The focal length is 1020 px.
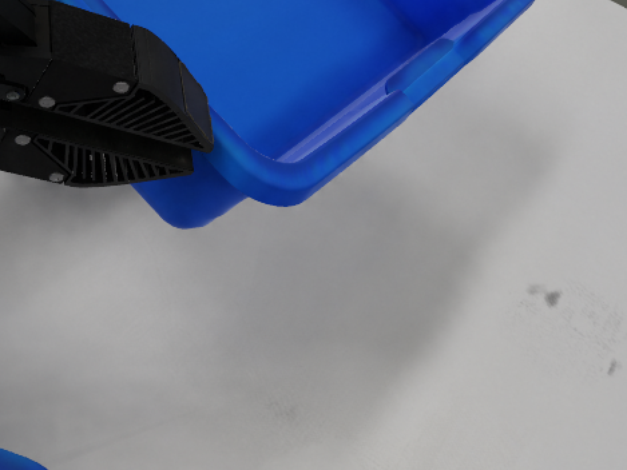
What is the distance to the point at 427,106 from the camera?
0.715 metres

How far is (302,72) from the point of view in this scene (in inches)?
21.84

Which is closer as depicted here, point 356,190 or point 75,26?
point 75,26

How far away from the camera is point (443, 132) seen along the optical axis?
27.45 inches

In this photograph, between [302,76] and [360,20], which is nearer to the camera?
[302,76]

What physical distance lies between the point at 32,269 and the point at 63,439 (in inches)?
4.00

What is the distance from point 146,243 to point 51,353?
9.1 centimetres

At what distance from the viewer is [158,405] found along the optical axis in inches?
18.70

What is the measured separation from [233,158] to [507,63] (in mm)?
462

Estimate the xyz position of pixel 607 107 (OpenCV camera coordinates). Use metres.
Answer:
(0.222, -0.096, 0.782)

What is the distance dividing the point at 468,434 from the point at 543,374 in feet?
0.228

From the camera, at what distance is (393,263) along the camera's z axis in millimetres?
591

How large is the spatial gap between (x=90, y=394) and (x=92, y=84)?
193 millimetres

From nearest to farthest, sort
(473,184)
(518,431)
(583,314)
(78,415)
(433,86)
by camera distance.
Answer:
(78,415), (433,86), (518,431), (583,314), (473,184)

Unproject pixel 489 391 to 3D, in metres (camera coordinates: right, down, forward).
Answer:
(0.092, 0.082, 0.542)

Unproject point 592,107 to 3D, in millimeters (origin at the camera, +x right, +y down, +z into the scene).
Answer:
(209, -96, 776)

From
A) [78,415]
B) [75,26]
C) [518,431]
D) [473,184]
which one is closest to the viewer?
[75,26]

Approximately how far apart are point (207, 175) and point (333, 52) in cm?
20.4

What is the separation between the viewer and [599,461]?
0.530m

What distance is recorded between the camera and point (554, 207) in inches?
26.49

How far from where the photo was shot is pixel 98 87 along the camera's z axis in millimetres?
323

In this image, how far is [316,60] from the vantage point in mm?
568
